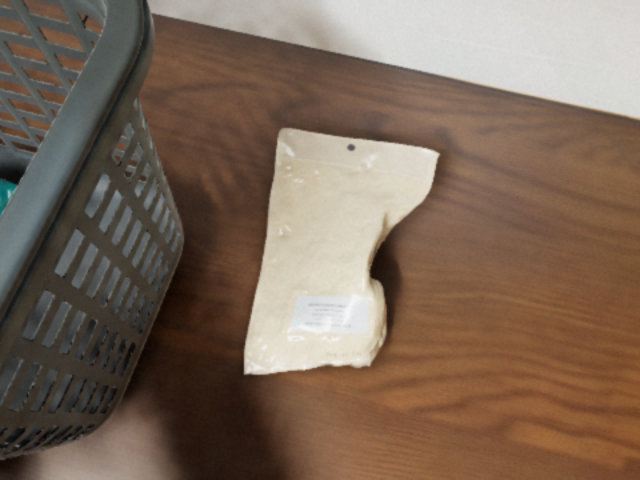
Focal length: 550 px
If I'm looking through this camera, how far away is the grey plastic basket at (76, 280)?
A. 37.1 inches B. 19.3 inches

B

If I'm looking through this camera, how far away is pixel (144, 332)?
A. 28.7 inches B. 45.5 inches C. 18.0 inches D. 72.3 inches

C

If I'm looking through this camera, how far away is pixel (186, 275)?
A. 95.4 inches B. 20.4 inches C. 44.1 inches D. 206.4 inches

B

If I'm looking through this camera, how far away is pixel (414, 86)?
A. 23.1 inches B. 13.1 inches C. 40.6 inches

A

If I'm looking through this camera, how far away is the cream bag at (296, 303)?
A. 34.7 inches B. 18.6 inches C. 121.1 inches D. 64.9 inches

B

If I'm looking through this camera, how far away is pixel (532, 206)?
A. 31.3 inches B. 20.9 inches

B

